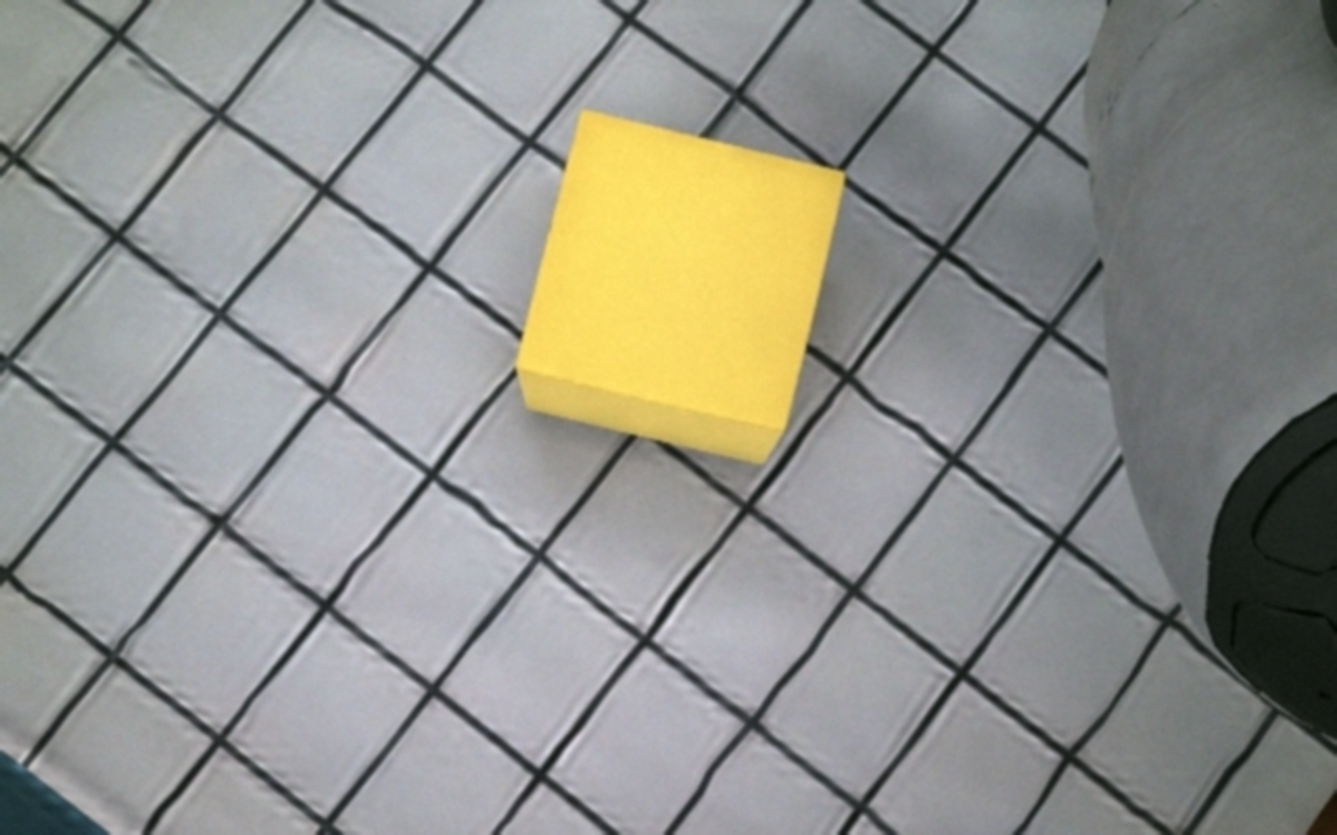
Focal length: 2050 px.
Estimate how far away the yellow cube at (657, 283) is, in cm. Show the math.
True size ≈ 7.1 cm
Edge pixels: (543, 256), (812, 320)
Size in pixels = sqrt((812 - 543)^2 + (320 - 256)^2) = 277 px
Distance = focal length * true size / size in pixels = 2050 * 7.1 / 277 = 52.5 cm
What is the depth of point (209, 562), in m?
0.577
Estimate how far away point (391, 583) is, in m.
0.577
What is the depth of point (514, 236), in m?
0.595
